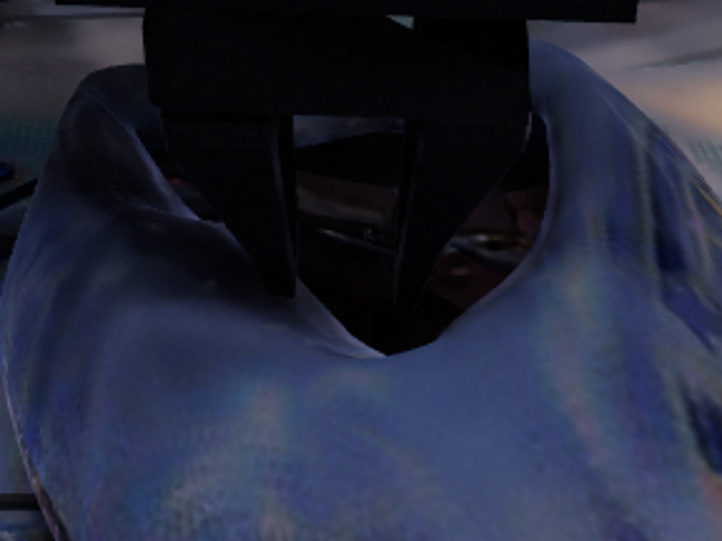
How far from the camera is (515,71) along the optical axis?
302 millimetres

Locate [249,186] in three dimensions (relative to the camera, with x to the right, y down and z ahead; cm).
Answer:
(-2.1, -1.6, 31.9)

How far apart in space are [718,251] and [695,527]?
77 millimetres

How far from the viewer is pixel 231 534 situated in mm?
305

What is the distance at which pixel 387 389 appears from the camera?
0.32 meters

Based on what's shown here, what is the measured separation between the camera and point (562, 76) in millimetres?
401

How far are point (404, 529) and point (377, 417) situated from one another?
2.4 cm

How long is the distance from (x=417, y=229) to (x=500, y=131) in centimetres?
3.7

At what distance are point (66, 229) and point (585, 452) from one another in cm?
13.4

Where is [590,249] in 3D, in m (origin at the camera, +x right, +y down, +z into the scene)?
(0.049, -0.005, 0.349)

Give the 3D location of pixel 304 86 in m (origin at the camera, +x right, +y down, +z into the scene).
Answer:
(-0.010, -0.034, 0.305)

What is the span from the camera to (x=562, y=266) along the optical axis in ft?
1.13

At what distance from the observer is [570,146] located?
1.257ft

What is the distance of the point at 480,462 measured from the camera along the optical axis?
309mm

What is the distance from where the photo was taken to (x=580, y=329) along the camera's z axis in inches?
13.03

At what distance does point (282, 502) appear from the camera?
0.30 meters
